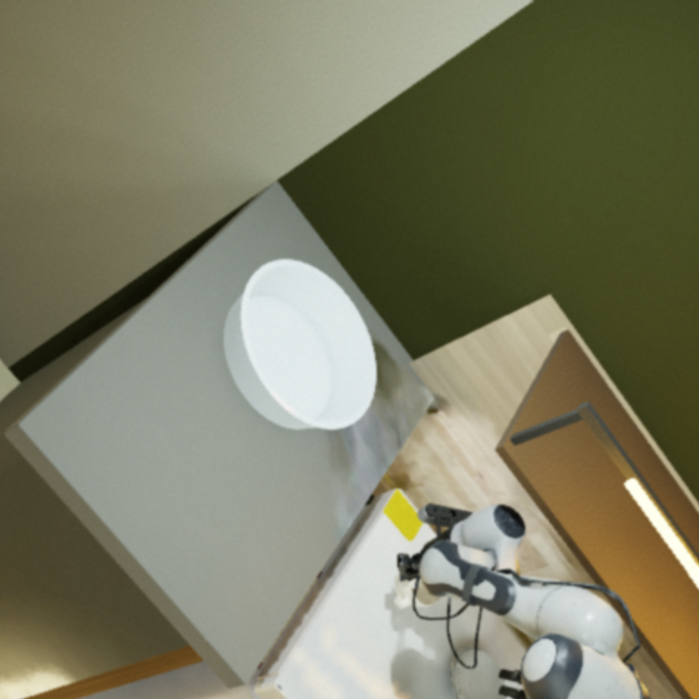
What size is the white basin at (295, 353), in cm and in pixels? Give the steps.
Physical span ≈ 31.5 cm
Edges: (242, 293), (363, 414)
Span in the image = sqrt((363 - 242)^2 + (414 - 293)^2) = 171 px
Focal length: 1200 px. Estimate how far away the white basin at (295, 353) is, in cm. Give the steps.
Depth = focal length * physical span / span in the image = 1200 * 31.5 / 171 = 221.1 cm
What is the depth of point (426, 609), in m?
2.579
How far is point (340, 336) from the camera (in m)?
2.273
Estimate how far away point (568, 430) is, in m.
2.165
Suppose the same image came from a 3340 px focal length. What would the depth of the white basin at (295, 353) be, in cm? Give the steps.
Depth = focal length * physical span / span in the image = 3340 * 31.5 / 171 = 615.3 cm
